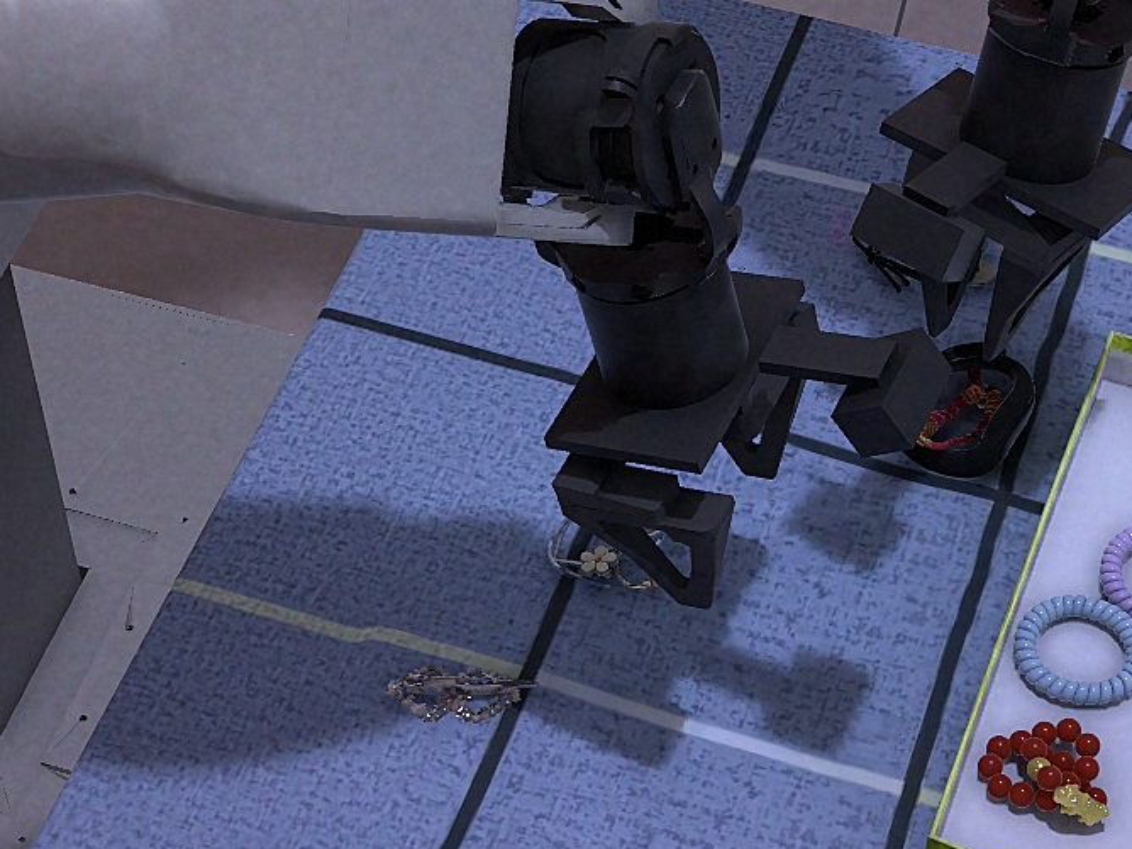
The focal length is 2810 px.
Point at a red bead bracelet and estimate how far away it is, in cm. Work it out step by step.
Pixel: (1044, 760)
Edges: (986, 783), (1099, 769)
Apparent size = √((1099 − 986)² + (783 − 769)²) = 114 px
Real size ≈ 4.5 cm
Distance from the camera = focal length × real size / apparent size = 2810 × 4.5 / 114 = 110.9 cm
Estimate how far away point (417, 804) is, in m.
1.137
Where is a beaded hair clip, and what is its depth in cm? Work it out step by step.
Pixel: (434, 685)
Edges: (384, 691), (520, 696)
Apparent size = √((520 − 384)² + (696 − 691)²) = 136 px
Real size ≈ 5.6 cm
Distance from the camera = focal length × real size / apparent size = 2810 × 5.6 / 136 = 115.7 cm
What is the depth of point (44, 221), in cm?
199.1
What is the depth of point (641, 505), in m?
1.054
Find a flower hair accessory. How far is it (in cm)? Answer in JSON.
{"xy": [597, 560], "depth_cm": 119.7}
